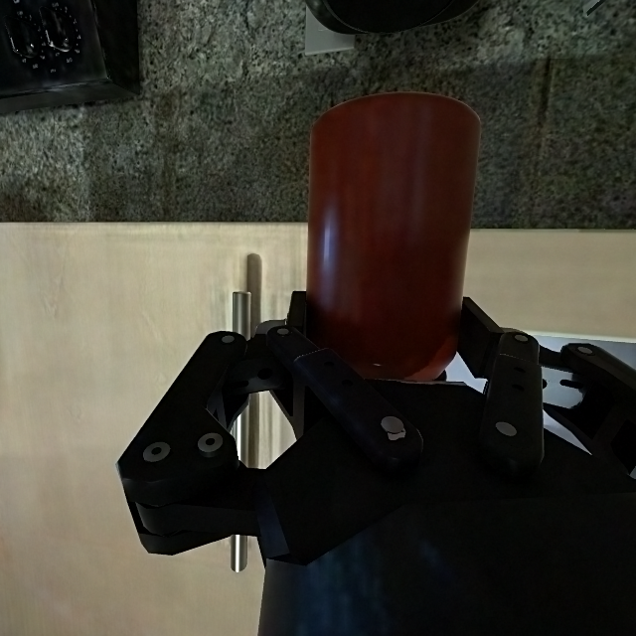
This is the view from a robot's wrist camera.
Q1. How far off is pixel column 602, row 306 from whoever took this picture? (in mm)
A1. 202 millimeters

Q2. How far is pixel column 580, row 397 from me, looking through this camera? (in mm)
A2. 111 millimeters

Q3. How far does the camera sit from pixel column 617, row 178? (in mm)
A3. 414 millimeters

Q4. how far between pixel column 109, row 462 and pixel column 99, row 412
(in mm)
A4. 49 millimeters

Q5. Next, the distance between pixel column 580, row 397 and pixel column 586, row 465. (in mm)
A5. 49 millimeters

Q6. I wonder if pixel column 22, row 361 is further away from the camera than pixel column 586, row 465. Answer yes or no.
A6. yes

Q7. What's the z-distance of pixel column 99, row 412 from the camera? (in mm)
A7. 305 millimeters

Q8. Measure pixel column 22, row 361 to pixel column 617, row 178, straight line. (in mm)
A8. 708 millimeters

